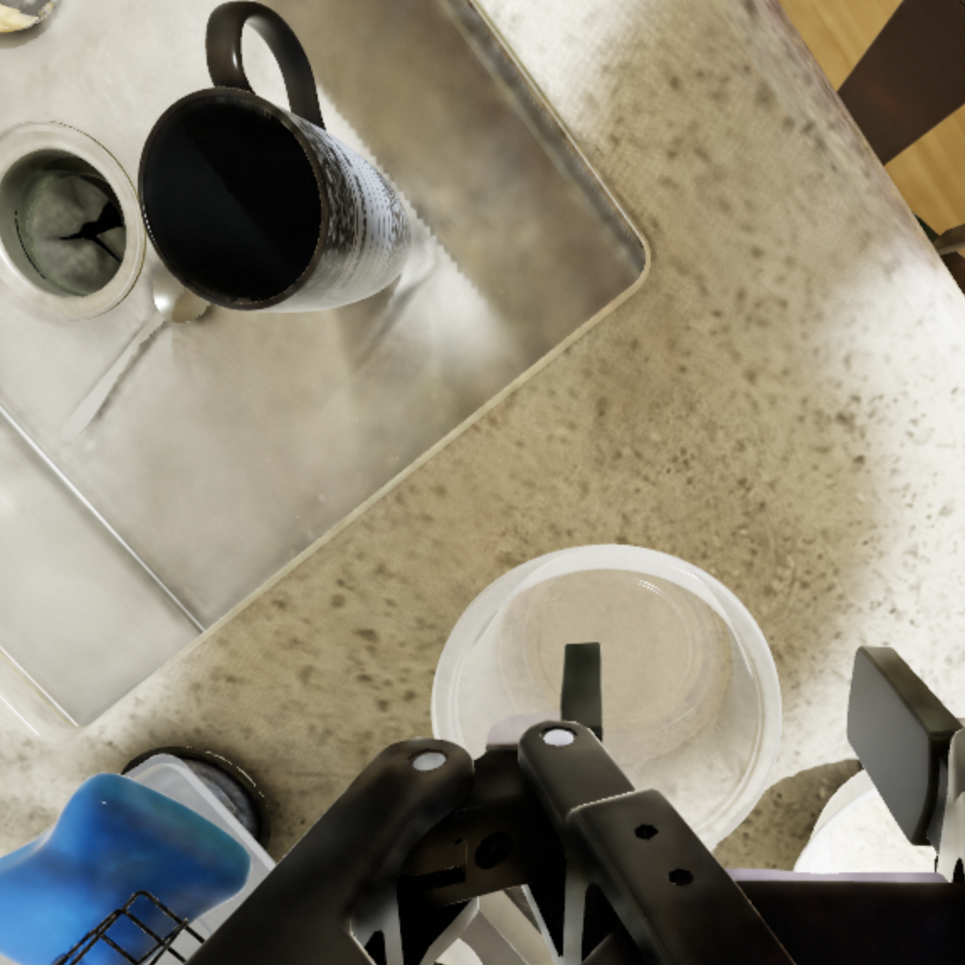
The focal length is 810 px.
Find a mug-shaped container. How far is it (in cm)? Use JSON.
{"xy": [303, 209], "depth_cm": 46.7}
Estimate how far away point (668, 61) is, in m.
0.318
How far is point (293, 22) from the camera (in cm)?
46.0
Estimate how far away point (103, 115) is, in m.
0.485
